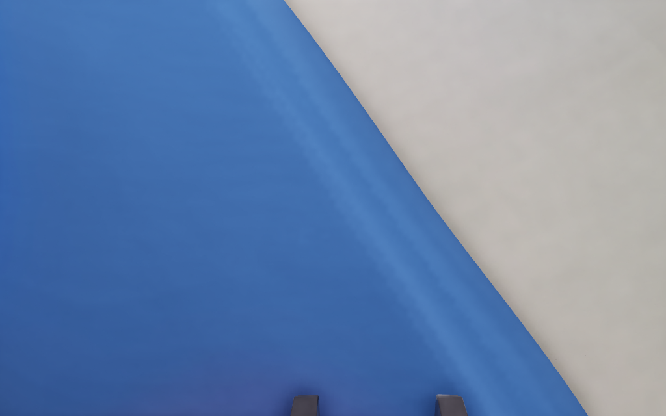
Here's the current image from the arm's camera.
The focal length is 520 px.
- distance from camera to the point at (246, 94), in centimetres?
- 20.5 cm
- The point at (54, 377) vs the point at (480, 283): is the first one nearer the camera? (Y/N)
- Y
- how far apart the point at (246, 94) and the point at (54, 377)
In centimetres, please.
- 12.1 cm
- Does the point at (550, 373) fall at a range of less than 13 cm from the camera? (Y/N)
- N
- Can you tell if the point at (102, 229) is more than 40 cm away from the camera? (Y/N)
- N
